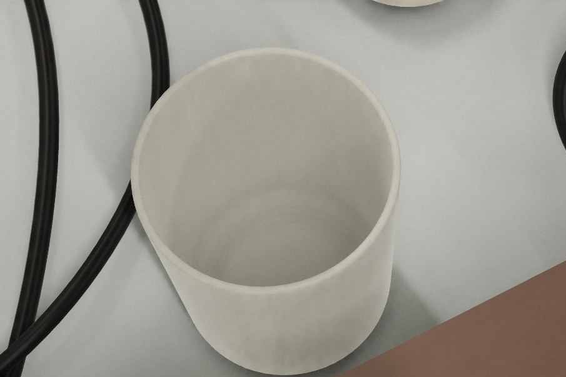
Does the pale cup seen at (276,286) surpass 0.1 m in width? Answer: nope
Work out how far the pale cup seen at (276,286) is from the camera's viewpoint. Answer: I'd say 0.512 m.
